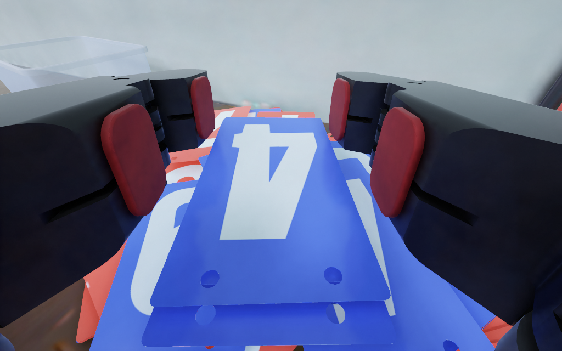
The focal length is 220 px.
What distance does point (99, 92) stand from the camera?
7.0cm

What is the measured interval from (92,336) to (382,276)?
15.8 cm

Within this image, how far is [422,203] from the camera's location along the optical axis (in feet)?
0.197

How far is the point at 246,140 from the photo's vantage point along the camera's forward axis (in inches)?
5.99

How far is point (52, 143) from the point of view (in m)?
0.047

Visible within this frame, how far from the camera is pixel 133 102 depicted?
0.074 meters

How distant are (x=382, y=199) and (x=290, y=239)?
0.038 m

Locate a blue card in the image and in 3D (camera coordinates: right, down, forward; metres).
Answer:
[297, 224], at (0.007, 0.021, 0.096)

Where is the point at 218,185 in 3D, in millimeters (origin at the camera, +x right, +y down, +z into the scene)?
(-33, 5, 116)

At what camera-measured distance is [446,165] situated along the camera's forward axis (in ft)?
0.174

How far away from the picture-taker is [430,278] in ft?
0.377

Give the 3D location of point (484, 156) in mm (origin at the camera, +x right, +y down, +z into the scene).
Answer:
(42, -4, 47)

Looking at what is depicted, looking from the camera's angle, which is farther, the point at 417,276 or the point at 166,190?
the point at 166,190

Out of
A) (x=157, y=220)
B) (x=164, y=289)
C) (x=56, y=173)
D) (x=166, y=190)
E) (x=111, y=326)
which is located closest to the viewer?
(x=56, y=173)

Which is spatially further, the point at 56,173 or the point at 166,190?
the point at 166,190

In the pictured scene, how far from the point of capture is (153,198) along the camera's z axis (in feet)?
0.263

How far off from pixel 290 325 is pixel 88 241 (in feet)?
0.207
